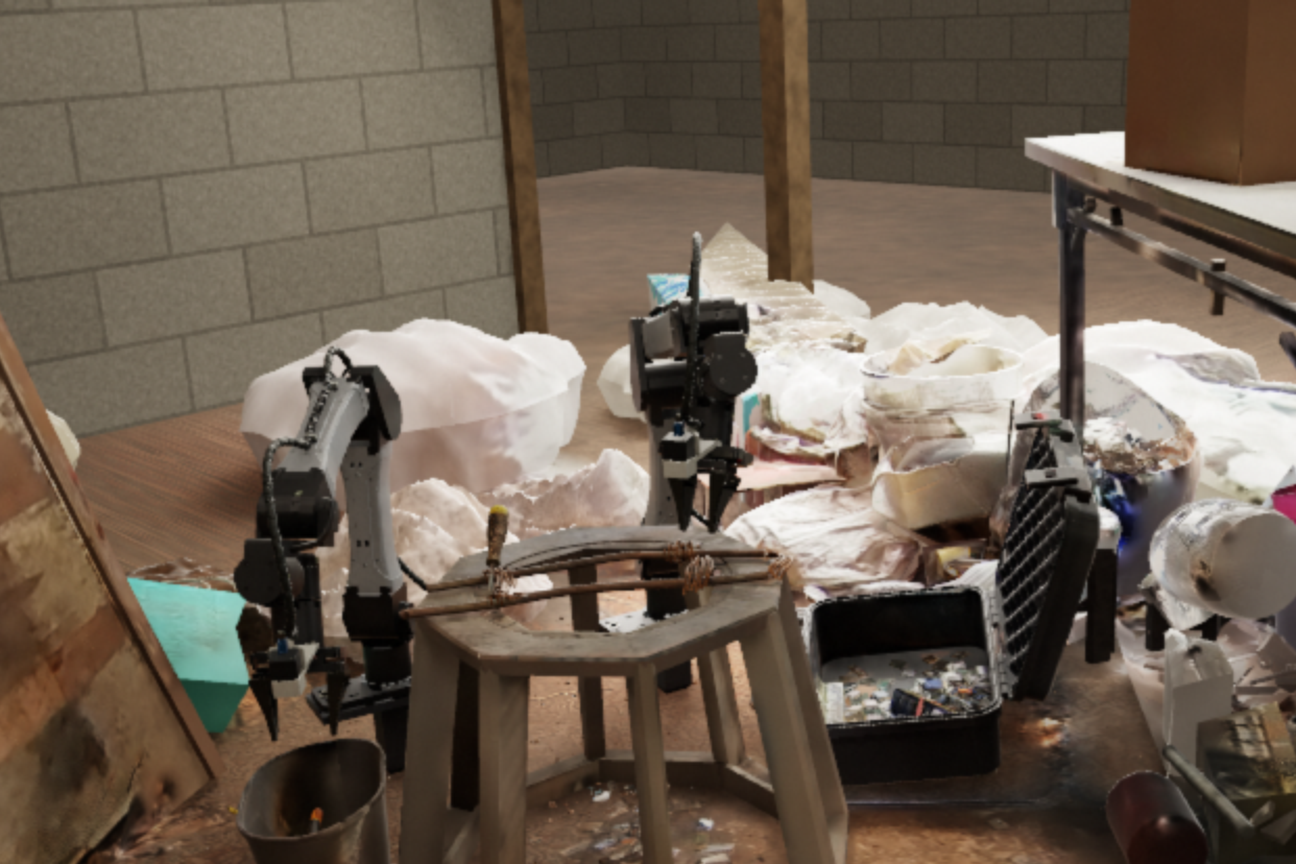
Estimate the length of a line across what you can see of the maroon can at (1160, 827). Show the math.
Real size ≈ 8.6 cm
Edges: (1120, 847), (1191, 812)
Apparent size = √((1191 - 1120)² + (847 - 812)²) = 79 px
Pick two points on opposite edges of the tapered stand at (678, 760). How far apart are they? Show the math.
Real size ≈ 50.4 cm
Edges: (404, 760), (834, 760)
Apparent size = 834 - 404 = 430 px
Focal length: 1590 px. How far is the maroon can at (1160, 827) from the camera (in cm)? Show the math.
Distance = focal length · real size / apparent size = 1590 · 8.6 / 79 = 173.1 cm
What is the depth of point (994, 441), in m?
2.670
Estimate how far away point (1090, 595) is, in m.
2.265
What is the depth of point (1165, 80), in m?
1.852
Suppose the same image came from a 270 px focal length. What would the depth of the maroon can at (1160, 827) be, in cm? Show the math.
Distance = focal length · real size / apparent size = 270 · 8.6 / 79 = 29.4 cm
